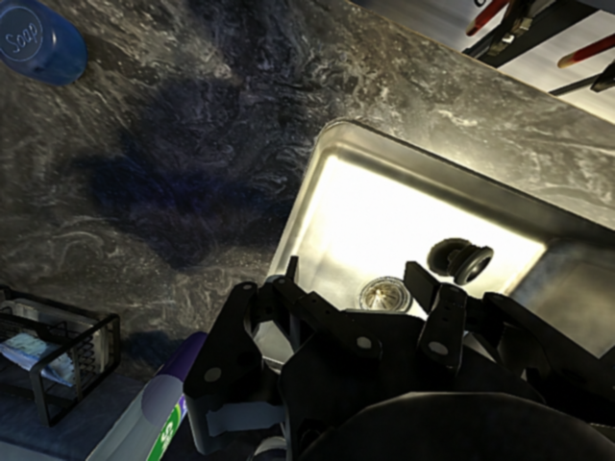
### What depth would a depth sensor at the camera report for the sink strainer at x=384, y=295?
around 44.3 cm

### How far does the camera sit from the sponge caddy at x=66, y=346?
around 24.3 cm

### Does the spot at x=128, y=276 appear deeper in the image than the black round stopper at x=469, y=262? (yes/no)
no

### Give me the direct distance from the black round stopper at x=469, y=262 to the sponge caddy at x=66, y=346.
around 60.7 cm

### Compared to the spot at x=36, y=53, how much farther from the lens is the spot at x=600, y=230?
around 5.8 cm

